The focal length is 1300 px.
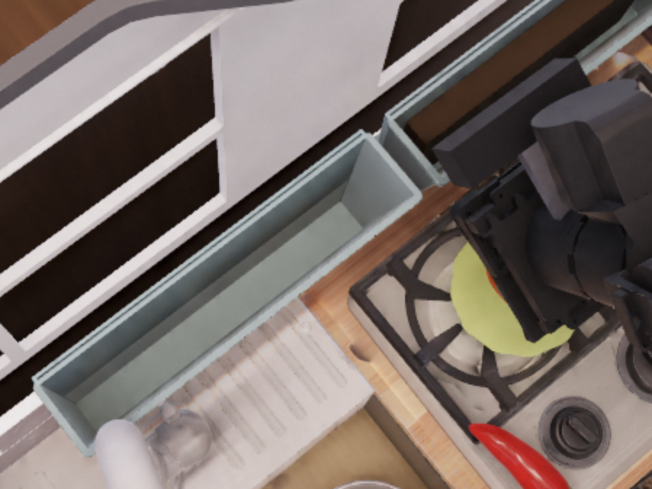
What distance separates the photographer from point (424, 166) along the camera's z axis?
76.7cm

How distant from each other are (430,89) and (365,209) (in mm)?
108

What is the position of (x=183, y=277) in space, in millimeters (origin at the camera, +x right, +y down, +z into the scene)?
(-82, 19, 747)

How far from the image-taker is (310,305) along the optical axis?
913 mm

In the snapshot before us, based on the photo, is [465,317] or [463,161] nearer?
[463,161]

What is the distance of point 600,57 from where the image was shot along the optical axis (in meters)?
0.793

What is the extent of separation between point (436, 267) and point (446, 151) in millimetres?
223

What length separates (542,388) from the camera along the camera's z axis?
0.886m

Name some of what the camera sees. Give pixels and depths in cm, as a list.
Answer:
- red pepper [532,467]: 85.7 cm
- stove knob [572,422]: 86.9 cm
- faucet handle [186,441]: 82.5 cm

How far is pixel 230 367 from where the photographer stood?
89.8cm

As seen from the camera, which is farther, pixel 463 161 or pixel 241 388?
pixel 241 388

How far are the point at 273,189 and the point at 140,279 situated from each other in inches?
7.08

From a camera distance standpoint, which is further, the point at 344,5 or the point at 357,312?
the point at 357,312

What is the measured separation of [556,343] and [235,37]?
17.77 inches

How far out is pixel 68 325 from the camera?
26.57 inches

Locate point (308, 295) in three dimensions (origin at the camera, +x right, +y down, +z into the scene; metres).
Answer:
(-0.012, 0.036, 0.915)

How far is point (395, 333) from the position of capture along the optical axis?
2.920 feet

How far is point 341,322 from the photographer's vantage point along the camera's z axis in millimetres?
911
